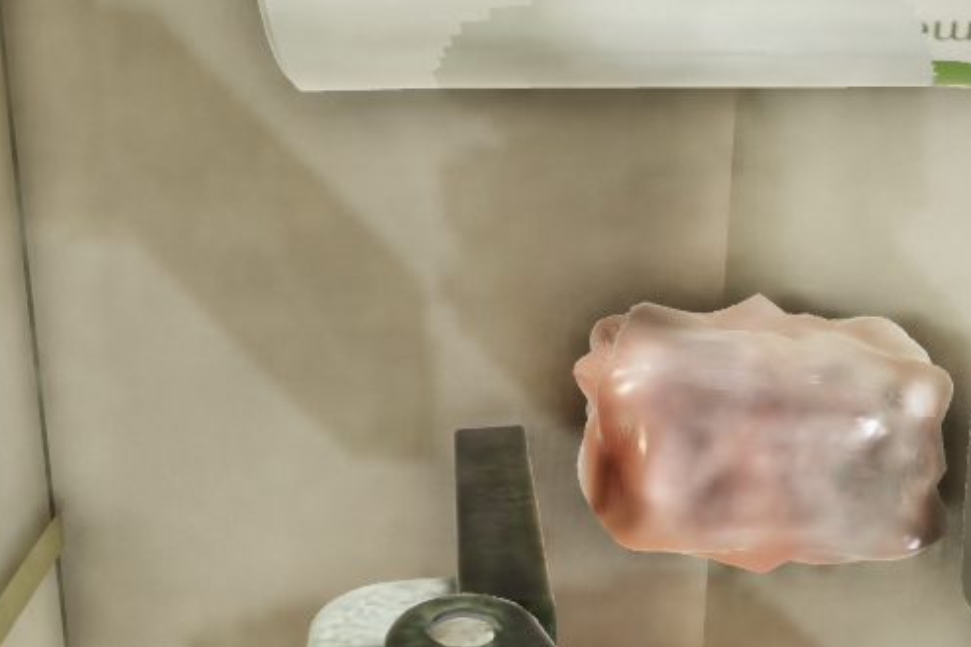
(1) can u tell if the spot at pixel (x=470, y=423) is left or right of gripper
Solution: Confirmed: left.
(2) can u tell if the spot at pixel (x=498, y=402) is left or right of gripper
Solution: Confirmed: left.
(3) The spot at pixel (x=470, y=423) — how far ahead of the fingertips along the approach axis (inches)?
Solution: The spot at pixel (x=470, y=423): 0.4 inches.
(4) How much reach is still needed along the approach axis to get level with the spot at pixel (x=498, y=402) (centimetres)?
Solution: It's 1.0 centimetres.
